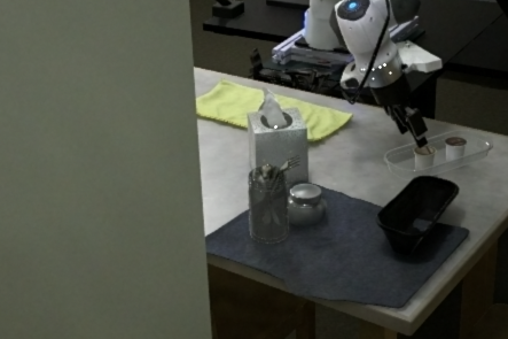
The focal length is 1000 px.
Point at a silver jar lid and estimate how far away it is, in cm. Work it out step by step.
Position in the image: (306, 198)
Endpoints: (290, 194), (321, 194)
Apparent size = 321 − 290 = 31 px
Real size ≈ 6.2 cm
Distance = focal length × real size ÷ apparent size = 1000 × 6.2 ÷ 31 = 200.0 cm
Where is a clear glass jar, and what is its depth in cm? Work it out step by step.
Position in the image: (262, 221)
Endpoints: (248, 206), (288, 206)
Apparent size = 288 − 248 = 40 px
Real size ≈ 7.7 cm
Distance = focal length × real size ÷ apparent size = 1000 × 7.7 ÷ 40 = 192.5 cm
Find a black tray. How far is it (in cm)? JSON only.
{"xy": [424, 199], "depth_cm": 201.7}
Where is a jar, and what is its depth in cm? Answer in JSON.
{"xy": [318, 209], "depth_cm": 197.9}
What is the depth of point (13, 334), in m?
2.083
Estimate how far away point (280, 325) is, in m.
2.286
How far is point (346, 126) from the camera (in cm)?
240.5
